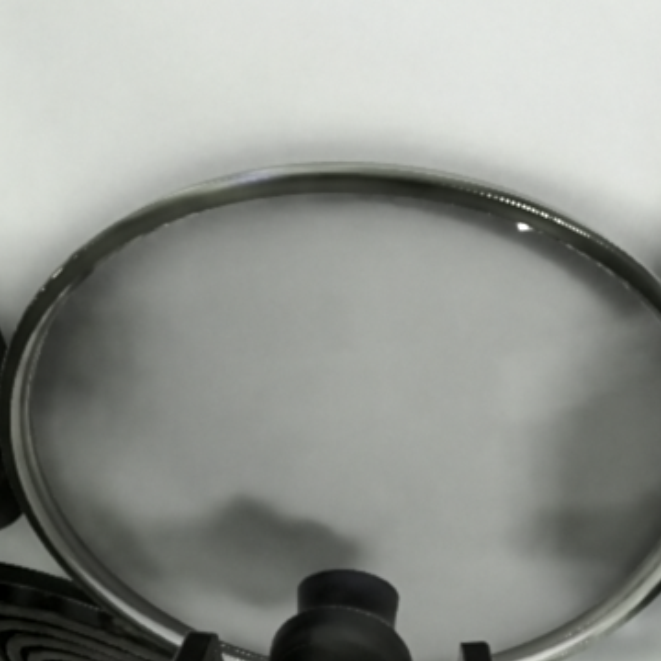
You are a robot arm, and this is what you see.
Q: Guess how far the glass lid at x=265, y=335 is from the lens.
A: 11.8 centimetres
Q: In this picture, how far from the camera is point x=94, y=182?
A: 12.6 centimetres
Q: Camera-to-point x=234, y=186 range?
A: 10.7 centimetres
Q: How far off is the glass lid at x=265, y=335 from point x=94, y=182?
A: 5.7 centimetres
Q: From this vantage point, how far off is point x=160, y=134?
A: 11.8 centimetres
Q: So how far away from us is point x=168, y=180 in this picture?
A: 12.4 centimetres
Q: How far do you reckon point x=166, y=74 is from point x=529, y=114?
A: 7.9 centimetres
Q: Give me the depth of point x=595, y=638.
A: 18.4 centimetres
